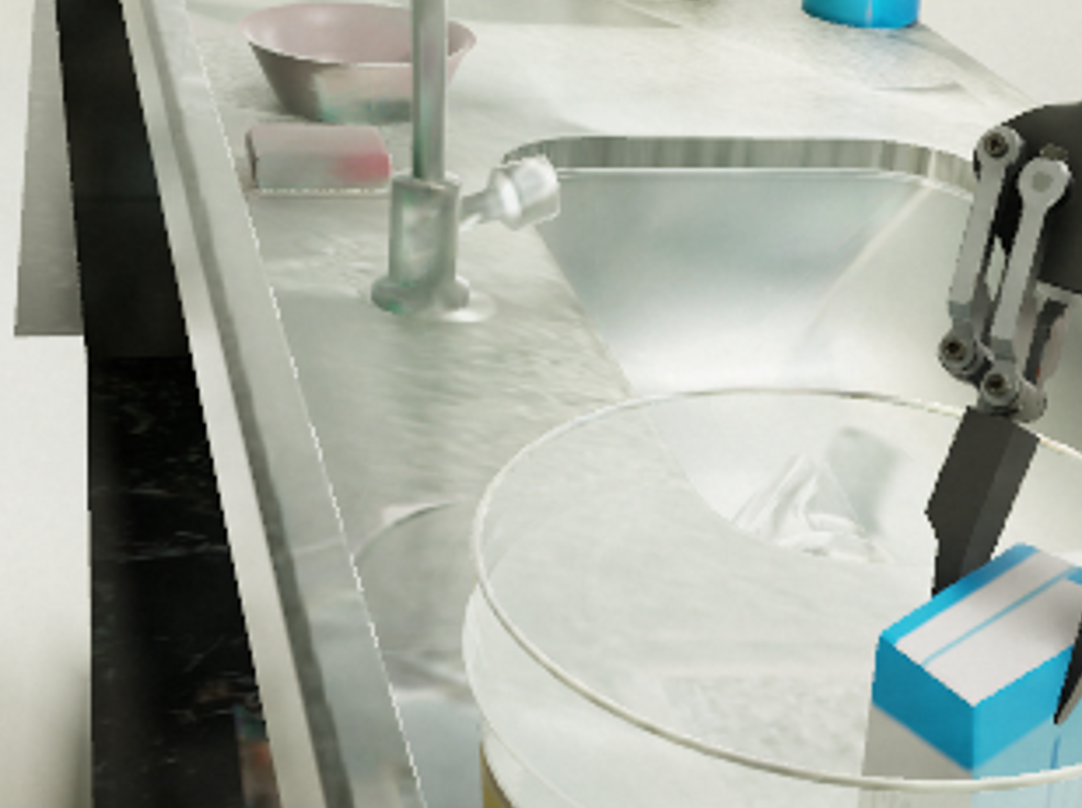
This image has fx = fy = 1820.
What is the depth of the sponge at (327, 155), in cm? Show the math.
True size ≈ 7.3 cm
Edge pixels: (248, 155), (387, 155)
Size in the image = 387 - 248 = 139 px
Distance = focal length × true size / size in the image = 1820 × 7.3 / 139 = 95.6 cm
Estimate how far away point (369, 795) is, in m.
0.434
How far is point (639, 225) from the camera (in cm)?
116.0
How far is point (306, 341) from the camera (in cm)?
82.6
